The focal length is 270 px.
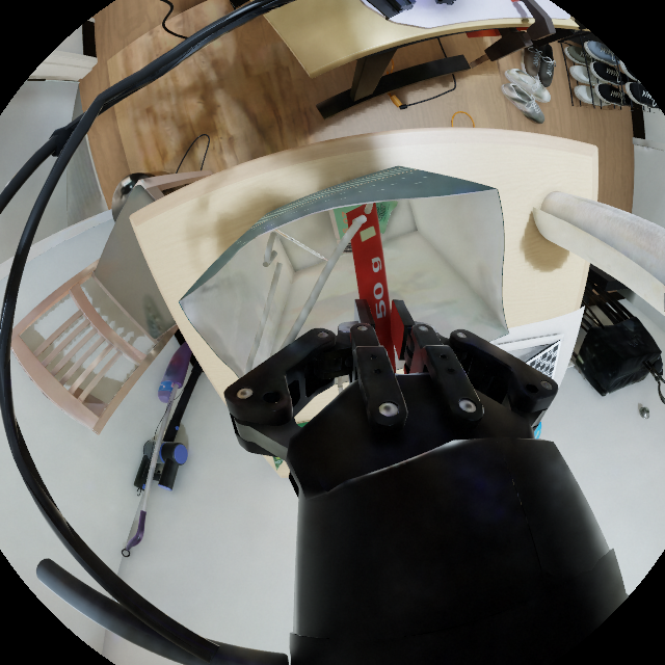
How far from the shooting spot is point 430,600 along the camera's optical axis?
2.2 cm

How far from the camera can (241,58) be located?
66.9 cm

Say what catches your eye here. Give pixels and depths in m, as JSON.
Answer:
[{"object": "grey trainer", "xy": [517, 100], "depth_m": 0.671}, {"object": "black boxy container", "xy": [609, 346], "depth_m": 0.682}, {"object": "wooden chair", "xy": [125, 289], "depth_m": 0.697}, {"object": "white paper sheet", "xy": [565, 323], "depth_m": 0.480}, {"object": "vacuum cleaner", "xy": [175, 451], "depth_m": 0.910}]

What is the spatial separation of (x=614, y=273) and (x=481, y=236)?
276mm

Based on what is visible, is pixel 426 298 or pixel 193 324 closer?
pixel 193 324

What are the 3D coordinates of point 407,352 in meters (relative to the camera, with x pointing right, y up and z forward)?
(0.038, -0.010, 0.136)

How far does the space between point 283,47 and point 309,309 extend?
4.153ft

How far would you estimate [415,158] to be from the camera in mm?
329

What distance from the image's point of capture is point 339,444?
7.2 centimetres

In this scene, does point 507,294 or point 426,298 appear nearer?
point 426,298

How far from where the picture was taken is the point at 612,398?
701 millimetres

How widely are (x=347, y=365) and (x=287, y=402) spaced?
4.9 cm

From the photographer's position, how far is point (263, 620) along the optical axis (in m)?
0.44

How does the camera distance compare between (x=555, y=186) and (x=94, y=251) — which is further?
(x=94, y=251)

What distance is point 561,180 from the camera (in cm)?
31.1

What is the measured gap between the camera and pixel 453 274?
0.27 m

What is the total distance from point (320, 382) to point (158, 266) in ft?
1.50

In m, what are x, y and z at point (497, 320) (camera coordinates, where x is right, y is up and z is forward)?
(0.133, 0.010, 0.193)
